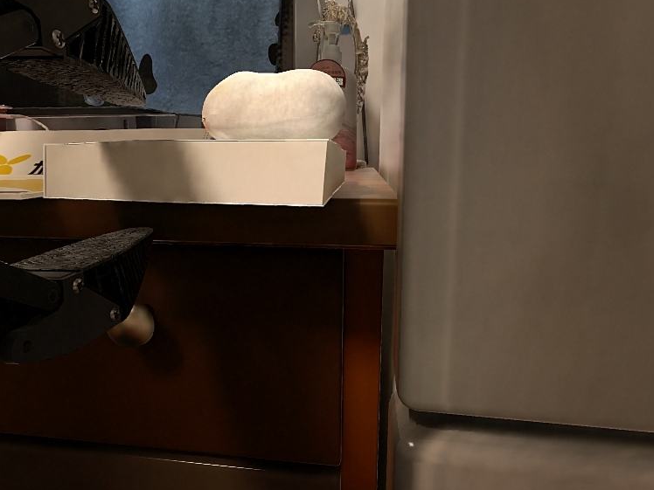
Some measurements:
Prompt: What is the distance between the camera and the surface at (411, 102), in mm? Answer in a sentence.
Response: Its depth is about 158 millimeters.

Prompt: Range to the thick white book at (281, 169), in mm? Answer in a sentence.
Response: It's roughly 155 millimeters from the lens.

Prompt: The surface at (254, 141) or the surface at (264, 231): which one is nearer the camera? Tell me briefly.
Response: the surface at (254, 141)

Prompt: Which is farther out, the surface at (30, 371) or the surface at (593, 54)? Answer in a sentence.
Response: The surface at (30, 371) is the more distant one.

